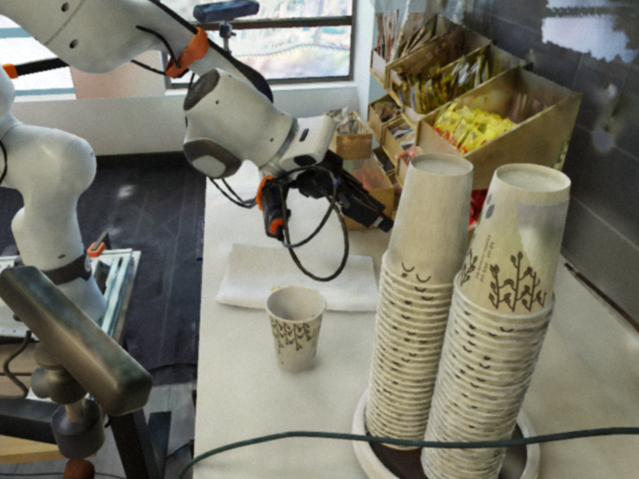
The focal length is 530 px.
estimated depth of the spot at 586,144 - 83.3 cm.
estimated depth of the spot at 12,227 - 90.9 cm.
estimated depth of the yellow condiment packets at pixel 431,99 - 88.9 cm.
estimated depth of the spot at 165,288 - 243.3 cm.
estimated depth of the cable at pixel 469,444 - 50.9 cm.
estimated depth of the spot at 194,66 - 79.2 cm.
